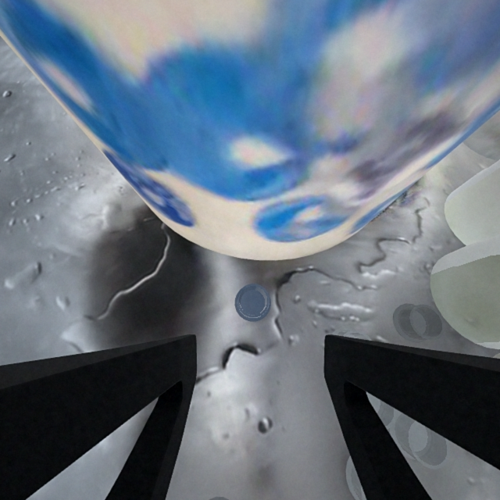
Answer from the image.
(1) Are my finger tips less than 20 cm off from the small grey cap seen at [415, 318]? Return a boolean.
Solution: true
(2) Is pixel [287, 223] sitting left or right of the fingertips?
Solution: right
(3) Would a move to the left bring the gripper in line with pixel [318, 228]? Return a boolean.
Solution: false
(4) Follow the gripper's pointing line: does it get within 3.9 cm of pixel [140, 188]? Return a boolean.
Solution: false
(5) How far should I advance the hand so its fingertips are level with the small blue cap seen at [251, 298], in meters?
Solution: approximately 0.065 m
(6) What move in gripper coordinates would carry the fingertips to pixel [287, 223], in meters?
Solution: 0.012 m to the right, then 0.044 m up, then 0.022 m forward
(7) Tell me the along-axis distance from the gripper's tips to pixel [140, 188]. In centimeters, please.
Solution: approximately 3.5 cm
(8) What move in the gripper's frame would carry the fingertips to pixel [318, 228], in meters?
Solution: 0.028 m to the right, then 0.042 m up, then 0.031 m forward
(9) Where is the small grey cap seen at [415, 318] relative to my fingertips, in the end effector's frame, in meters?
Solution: 0.098 m to the right, then 0.012 m down, then 0.061 m forward
